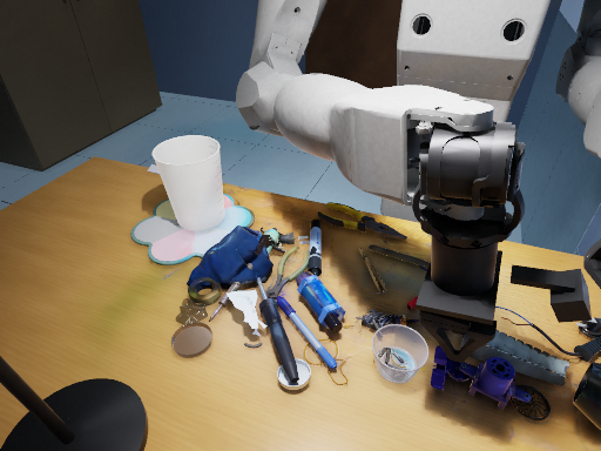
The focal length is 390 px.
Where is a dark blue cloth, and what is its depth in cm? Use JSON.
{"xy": [224, 256], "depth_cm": 58.8}
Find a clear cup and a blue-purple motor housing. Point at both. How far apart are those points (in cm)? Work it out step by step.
Clear cup: pixel (414, 355), depth: about 47.6 cm
Blue-purple motor housing: pixel (498, 385), depth: about 41.6 cm
Difference in the image plane: about 7.2 cm
Depth difference = 47.6 - 41.6 = 6.0 cm
Straight-line distance = sqrt(difference in the image plane^2 + depth difference^2) = sqrt(7.2^2 + 6.0^2) = 9.4 cm
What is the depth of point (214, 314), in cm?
53.2
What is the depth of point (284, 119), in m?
0.517
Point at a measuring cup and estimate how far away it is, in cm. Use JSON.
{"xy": [189, 175], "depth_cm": 60.2}
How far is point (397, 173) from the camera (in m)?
0.355
